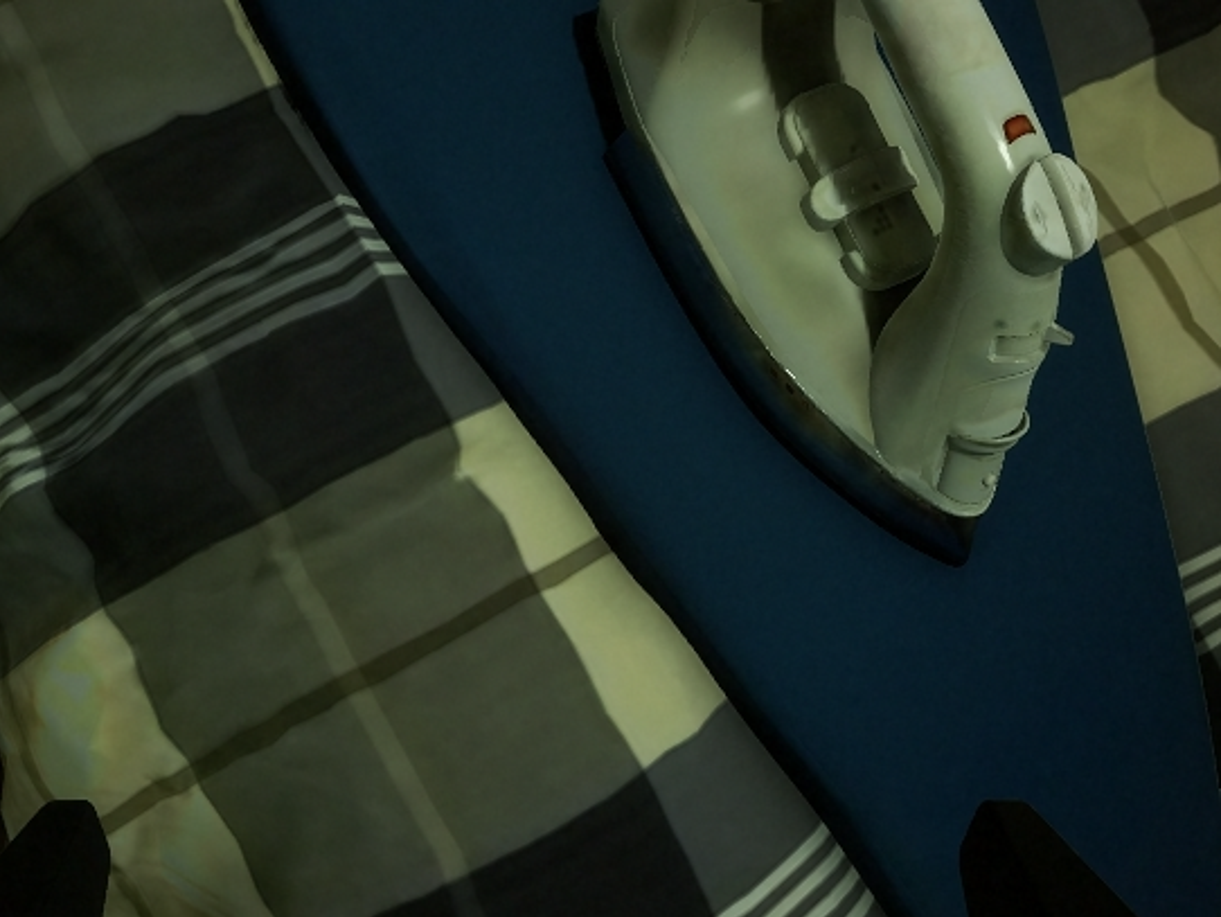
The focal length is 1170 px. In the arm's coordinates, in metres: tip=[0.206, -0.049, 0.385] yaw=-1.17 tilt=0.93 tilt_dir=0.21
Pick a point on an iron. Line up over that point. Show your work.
Iron: at (812, 208)
Spot straight below the gripper: (296, 781)
Offset right in the image: about 0.167 m
Offset up in the image: about 0.197 m
Image right, in the arm's axes = (cos(yaw), sin(yaw)) = (cos(-1.17), sin(-1.17)) = (0.390, -0.921)
Image up, in the arm's axes = (-sin(yaw), cos(yaw)) = (0.921, 0.390)
Move = offset right * image right + offset up * image up = 0.167 * (0.390, -0.921) + 0.197 * (0.921, 0.390) = (0.247, -0.077) m
Goal = tip + move = (0.206, -0.049) + (0.247, -0.077) = (0.453, -0.126) m
Distance to move = sqrt(0.247^2 + (-0.077)^2) = 0.259 m
Already lined up (within 0.02 m)? 0.259 >= 0.02, so no
